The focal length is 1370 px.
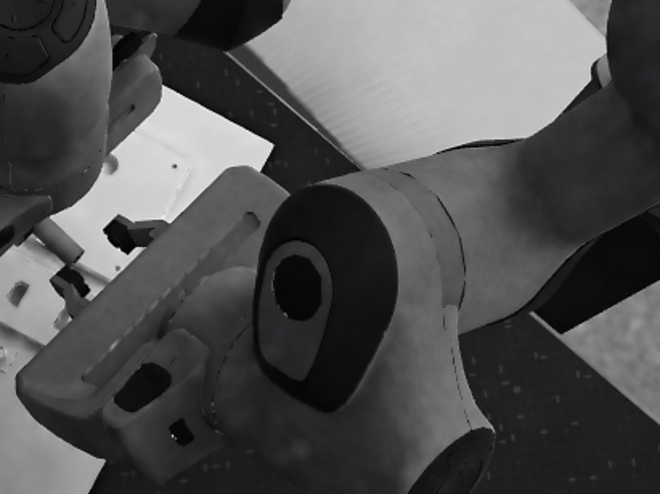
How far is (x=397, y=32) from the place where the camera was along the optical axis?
1673 mm

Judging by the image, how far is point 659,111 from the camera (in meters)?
0.519

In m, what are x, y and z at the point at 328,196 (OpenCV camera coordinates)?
(-0.001, -0.024, 0.657)

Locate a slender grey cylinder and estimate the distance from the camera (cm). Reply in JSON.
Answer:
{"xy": [57, 238], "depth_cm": 86.5}

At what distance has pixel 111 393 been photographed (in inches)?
29.30

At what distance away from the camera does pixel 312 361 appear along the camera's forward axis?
0.658 m

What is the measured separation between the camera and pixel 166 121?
103.5 centimetres

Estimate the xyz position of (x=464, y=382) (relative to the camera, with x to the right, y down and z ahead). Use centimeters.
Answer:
(6.6, 6.6, 67.7)

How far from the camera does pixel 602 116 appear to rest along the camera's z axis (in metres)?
0.666

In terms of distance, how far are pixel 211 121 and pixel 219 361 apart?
1.167ft

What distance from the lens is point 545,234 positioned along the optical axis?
2.338ft

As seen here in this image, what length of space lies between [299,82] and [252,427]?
3.119 ft

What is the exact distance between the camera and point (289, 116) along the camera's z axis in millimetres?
1066
